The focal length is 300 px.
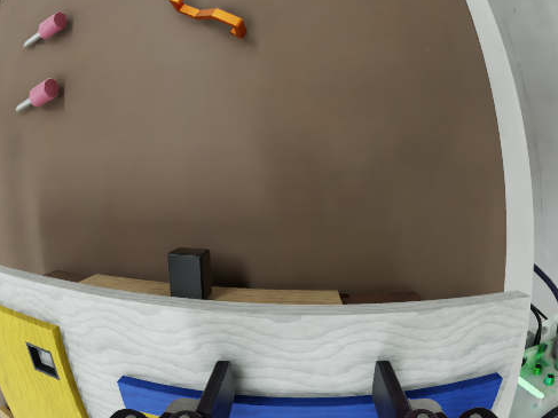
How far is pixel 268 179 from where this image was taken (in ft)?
0.654

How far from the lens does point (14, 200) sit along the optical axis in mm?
218

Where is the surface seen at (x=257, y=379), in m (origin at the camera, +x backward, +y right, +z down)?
(-0.122, -0.011, 0.079)

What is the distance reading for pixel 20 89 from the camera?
20.7 cm

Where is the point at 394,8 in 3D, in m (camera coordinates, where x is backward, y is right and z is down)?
(-0.181, 0.086, -0.156)

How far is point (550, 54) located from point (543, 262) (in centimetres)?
62.2

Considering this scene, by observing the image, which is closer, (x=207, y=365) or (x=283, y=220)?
(x=207, y=365)

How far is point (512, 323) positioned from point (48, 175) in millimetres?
355

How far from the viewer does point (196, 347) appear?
0.123 metres

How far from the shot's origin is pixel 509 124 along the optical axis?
184 mm

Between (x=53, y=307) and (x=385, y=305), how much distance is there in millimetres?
177

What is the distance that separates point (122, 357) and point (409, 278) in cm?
19.4

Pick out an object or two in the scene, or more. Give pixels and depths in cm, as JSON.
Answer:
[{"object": "hook", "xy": [220, 14], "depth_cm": 17.0}, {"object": "white rectangular box", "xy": [148, 329], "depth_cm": 12.4}, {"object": "pin", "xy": [55, 23], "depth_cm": 18.0}]

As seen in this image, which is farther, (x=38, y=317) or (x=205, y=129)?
(x=205, y=129)

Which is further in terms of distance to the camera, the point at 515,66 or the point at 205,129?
the point at 515,66

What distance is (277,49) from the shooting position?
0.190 metres

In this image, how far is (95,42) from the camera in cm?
19.8

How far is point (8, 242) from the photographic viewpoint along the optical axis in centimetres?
22.3
